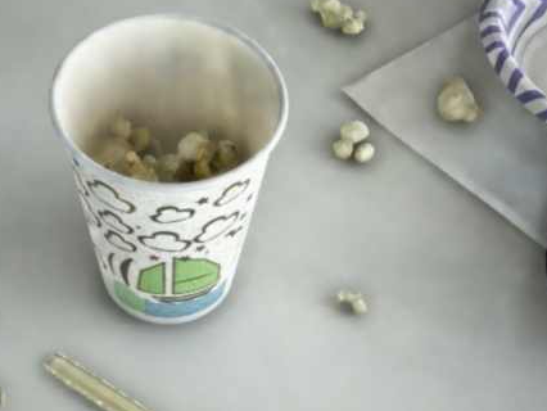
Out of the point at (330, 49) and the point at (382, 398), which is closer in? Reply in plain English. The point at (382, 398).
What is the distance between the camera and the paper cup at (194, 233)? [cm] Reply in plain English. Approximately 44.9 cm.
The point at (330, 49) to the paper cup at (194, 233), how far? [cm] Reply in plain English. It's about 20.7 cm.
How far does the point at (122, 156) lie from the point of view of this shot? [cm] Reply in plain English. The depth is 48.5 cm.
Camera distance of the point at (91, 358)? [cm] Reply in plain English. I'd say 50.1 cm.
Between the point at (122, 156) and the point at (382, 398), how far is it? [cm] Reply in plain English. Just about 14.9 cm.
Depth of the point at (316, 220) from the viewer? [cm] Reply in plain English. Roughly 55.5 cm from the viewpoint.
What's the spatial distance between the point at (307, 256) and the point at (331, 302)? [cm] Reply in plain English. Around 2.7 cm.
